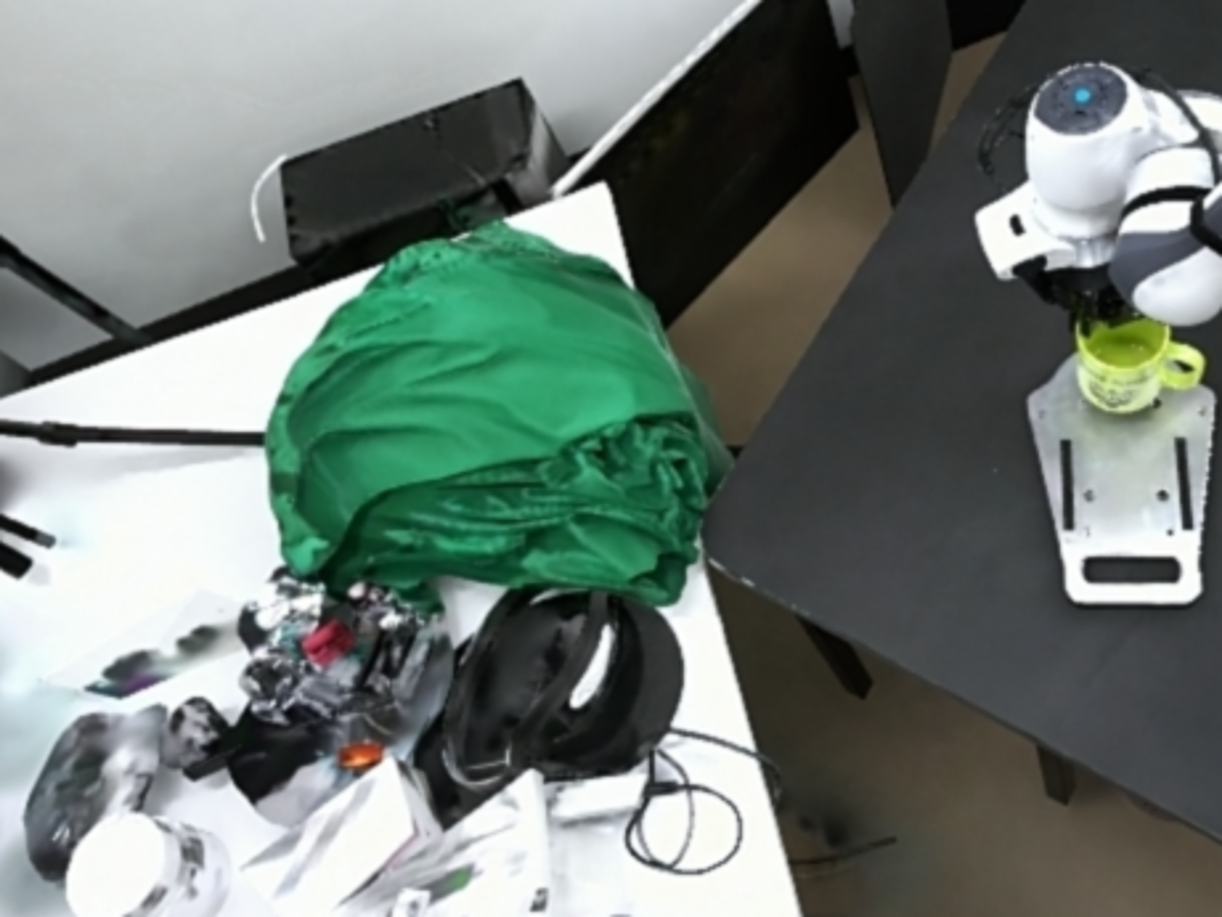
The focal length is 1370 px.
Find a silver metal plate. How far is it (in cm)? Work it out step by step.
Pixel: (1141, 520)
Edges: (1045, 481), (1205, 481)
Size in pixels = 1205 - 1045 = 160 px
Physical size ≈ 15.4 cm
Distance = focal length · physical size / size in pixels = 1370 · 15.4 / 160 = 131.9 cm
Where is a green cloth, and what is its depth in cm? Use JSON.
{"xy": [573, 454], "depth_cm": 140.8}
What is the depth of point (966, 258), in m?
1.54
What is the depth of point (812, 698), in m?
2.03
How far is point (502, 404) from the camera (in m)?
1.40
